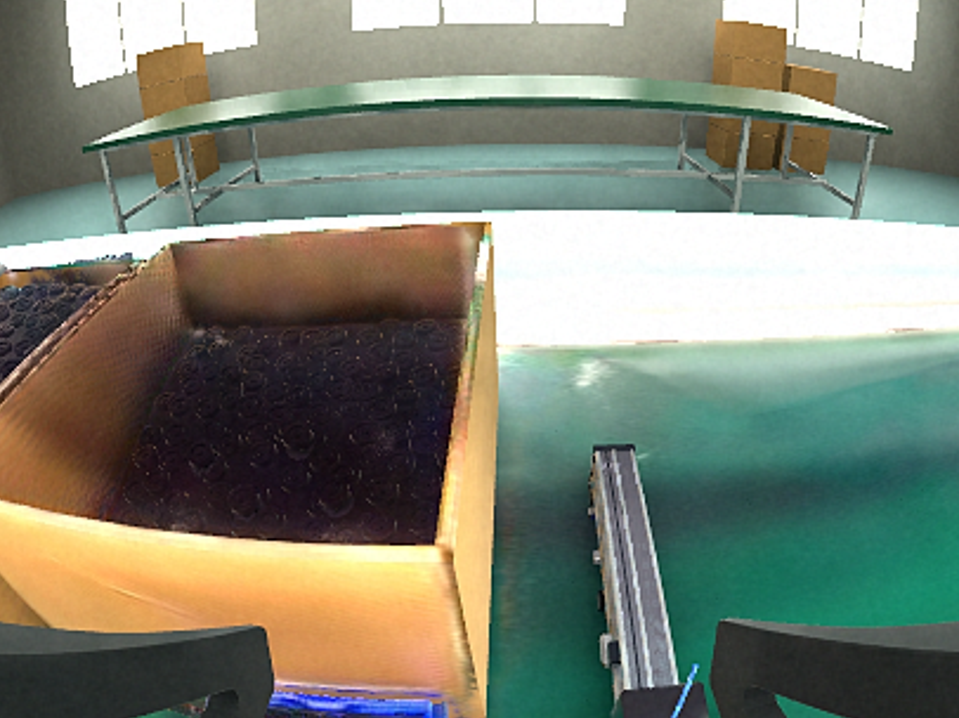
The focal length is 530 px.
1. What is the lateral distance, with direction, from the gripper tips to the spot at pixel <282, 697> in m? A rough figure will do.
For the spot at pixel <282, 697>: 0.11m to the left.
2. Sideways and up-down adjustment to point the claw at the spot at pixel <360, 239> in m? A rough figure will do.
0.12m to the left and 0.15m up to line up with the spot at pixel <360, 239>.
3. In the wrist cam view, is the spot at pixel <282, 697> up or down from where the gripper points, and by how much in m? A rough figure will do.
0.12m down in the wrist view.
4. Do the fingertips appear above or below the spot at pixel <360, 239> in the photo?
The fingertips appear below the spot at pixel <360, 239> in the photo.
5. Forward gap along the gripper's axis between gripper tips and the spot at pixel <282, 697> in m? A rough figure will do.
Roughly 0.14m ahead of the tips.
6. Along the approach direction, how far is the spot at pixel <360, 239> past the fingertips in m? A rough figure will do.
Looks like 0.34m.
